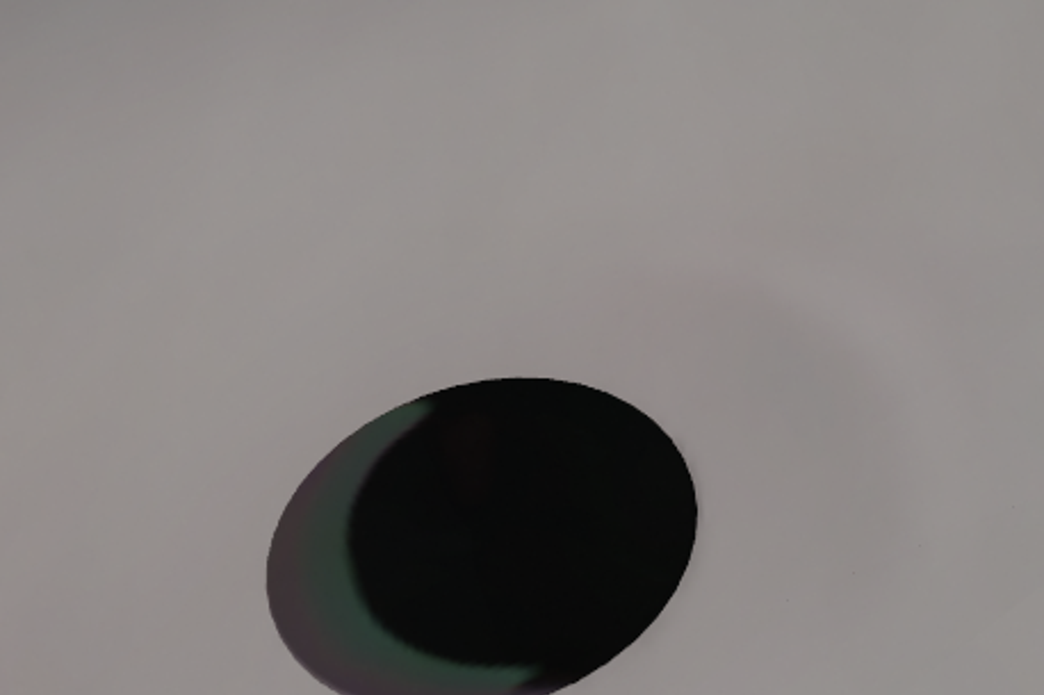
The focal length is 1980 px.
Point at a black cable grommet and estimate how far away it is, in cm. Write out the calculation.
Location: (472, 484)
Opposite edges: (271, 617), (690, 477)
Size in the image = sqrt((690 - 271)^2 + (617 - 477)^2) = 442 px
True size ≈ 4.8 cm
Depth = focal length * true size / size in the image = 1980 * 4.8 / 442 = 21.5 cm
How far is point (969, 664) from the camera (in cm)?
19.8
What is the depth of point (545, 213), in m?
0.251
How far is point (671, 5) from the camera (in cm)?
27.4
